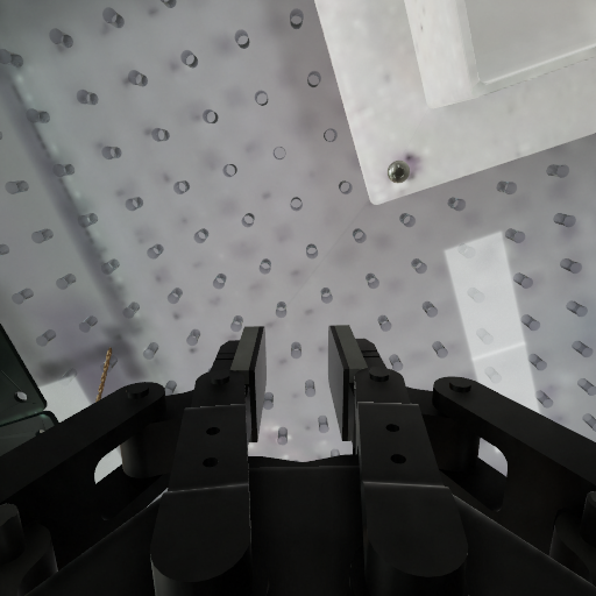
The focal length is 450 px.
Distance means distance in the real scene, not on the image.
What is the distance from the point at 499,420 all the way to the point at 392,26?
171 millimetres

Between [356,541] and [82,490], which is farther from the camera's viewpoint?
[82,490]

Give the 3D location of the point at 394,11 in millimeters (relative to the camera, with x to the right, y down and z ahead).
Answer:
(40, -120, 189)

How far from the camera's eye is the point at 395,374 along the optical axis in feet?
0.374

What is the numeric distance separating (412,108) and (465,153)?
32 millimetres

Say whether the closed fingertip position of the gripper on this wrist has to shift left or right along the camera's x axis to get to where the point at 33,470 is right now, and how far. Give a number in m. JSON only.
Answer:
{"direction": "left", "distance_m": 0.046}

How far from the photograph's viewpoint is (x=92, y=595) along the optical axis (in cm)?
5.7

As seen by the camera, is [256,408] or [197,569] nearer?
[197,569]

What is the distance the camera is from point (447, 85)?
17.0cm

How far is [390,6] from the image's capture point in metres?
0.188

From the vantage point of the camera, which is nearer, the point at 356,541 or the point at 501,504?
the point at 356,541

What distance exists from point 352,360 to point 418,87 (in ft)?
0.451

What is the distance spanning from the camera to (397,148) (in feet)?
0.677

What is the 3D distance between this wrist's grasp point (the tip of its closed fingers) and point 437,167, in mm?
119

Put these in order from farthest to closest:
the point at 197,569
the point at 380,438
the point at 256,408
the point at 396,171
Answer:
the point at 396,171
the point at 256,408
the point at 380,438
the point at 197,569

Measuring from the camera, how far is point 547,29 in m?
0.191

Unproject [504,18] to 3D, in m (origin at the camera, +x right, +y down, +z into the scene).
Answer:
(0.086, -0.117, 0.189)

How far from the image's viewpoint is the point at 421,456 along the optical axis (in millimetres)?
74

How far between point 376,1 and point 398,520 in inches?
7.90

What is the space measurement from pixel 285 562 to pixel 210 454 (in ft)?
0.070

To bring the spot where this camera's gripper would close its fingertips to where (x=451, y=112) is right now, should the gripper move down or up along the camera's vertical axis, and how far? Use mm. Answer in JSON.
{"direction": "up", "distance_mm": 104}

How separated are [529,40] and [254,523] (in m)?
0.216

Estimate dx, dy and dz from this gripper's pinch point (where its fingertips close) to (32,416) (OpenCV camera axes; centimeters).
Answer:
(-14.7, 4.4, 9.9)

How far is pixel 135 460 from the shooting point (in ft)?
0.342

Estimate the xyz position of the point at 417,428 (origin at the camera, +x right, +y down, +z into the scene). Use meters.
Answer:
(0.022, 0.024, 0.082)

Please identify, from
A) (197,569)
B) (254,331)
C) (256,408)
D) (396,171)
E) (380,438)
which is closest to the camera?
(197,569)

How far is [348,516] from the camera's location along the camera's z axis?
0.229 ft
